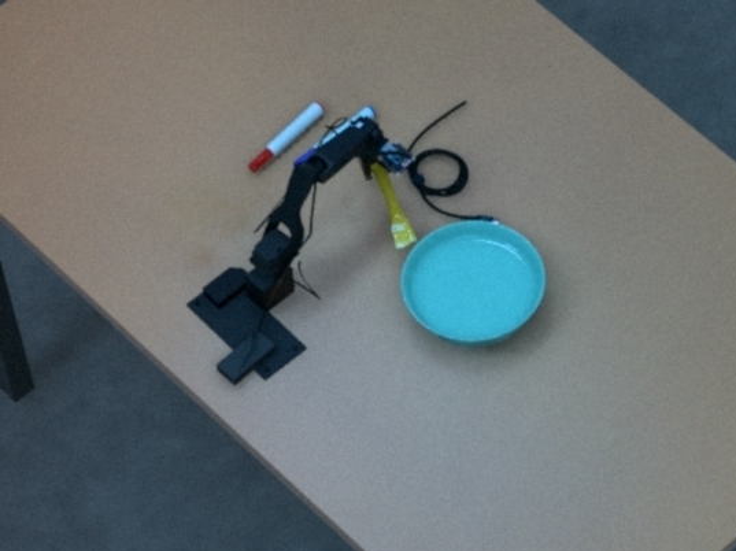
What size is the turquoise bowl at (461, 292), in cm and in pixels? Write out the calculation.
Actual span ≈ 17.8 cm
Opposite edges: (425, 237), (522, 325)
Span in pixels = √((522 - 425)² + (325 - 237)²) = 131 px
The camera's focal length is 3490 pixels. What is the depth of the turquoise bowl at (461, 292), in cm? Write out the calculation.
Distance = focal length × actual span / span in pixels = 3490 × 17.8 / 131 = 474.2 cm
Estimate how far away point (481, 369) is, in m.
4.470
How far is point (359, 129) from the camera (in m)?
4.480
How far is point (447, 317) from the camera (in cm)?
448.5
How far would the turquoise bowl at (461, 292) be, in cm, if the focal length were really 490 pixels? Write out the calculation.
Distance = focal length × actual span / span in pixels = 490 × 17.8 / 131 = 66.6 cm
